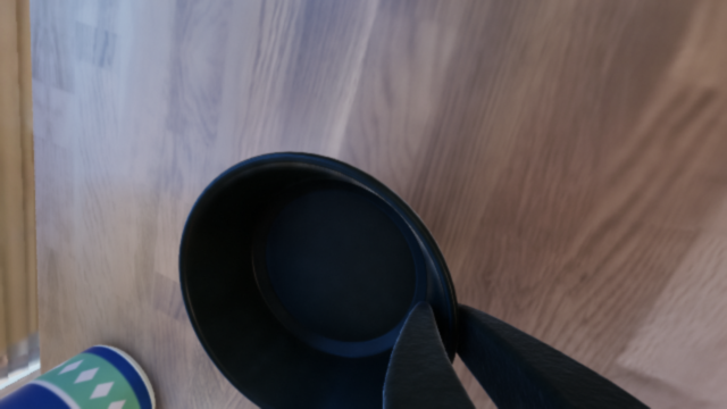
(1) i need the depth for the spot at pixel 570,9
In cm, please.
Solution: 16.7 centimeters
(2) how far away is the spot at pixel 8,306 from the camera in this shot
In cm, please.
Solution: 39.9 centimeters
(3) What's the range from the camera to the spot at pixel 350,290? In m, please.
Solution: 0.176 meters
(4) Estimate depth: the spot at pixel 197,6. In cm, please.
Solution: 23.2 centimeters
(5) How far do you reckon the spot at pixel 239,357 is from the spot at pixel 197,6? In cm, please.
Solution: 22.9 centimeters
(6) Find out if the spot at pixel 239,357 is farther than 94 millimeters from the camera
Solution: Yes
